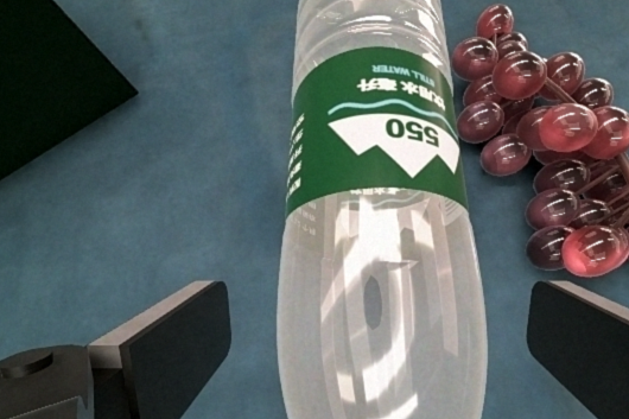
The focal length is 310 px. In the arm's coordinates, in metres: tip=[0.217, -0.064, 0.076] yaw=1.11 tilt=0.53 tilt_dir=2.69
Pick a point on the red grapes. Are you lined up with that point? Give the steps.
Red grapes: at (611, 188)
Going straight down, the gripper lands at: (371, 319)
Error right in the picture ≈ 0.106 m
Error up in the picture ≈ 0.055 m
Picture right, in the arm's axes = (cos(yaw), sin(yaw)) = (cos(1.11), sin(1.11)) = (0.445, 0.896)
Picture up, in the arm's axes = (-sin(yaw), cos(yaw)) = (-0.896, 0.445)
Move = error right × picture right + error up × picture up = 0.106 × (0.445, 0.896) + 0.055 × (-0.896, 0.445) = (-0.002, 0.119) m
Goal = tip + move = (0.217, -0.064) + (-0.002, 0.119) = (0.215, 0.055) m
Length of the move = √((-0.002)² + 0.119²) = 0.119 m
Lined up (within 0.02 m)? 0.119 ≥ 0.02, so no
